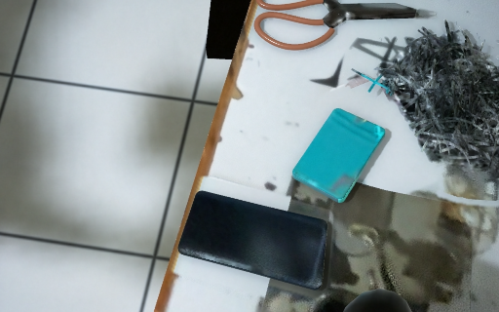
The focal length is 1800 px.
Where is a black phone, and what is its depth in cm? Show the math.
Location: (300, 248)
Endpoints: (187, 219), (324, 256)
Apparent size = sqrt((324 - 187)**2 + (256 - 219)**2) = 142 px
Physical size ~ 16.2 cm
Depth = focal length * physical size / apparent size = 1800 * 16.2 / 142 = 205.4 cm
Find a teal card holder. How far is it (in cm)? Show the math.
Location: (336, 155)
Endpoints: (314, 138), (364, 169)
Apparent size = sqrt((364 - 314)**2 + (169 - 138)**2) = 59 px
Physical size ~ 7.0 cm
Depth = focal length * physical size / apparent size = 1800 * 7.0 / 59 = 213.6 cm
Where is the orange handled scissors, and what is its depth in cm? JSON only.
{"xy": [355, 10], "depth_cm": 217.9}
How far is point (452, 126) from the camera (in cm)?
208.6
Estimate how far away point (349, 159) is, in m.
2.067
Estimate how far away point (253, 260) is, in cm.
201.0
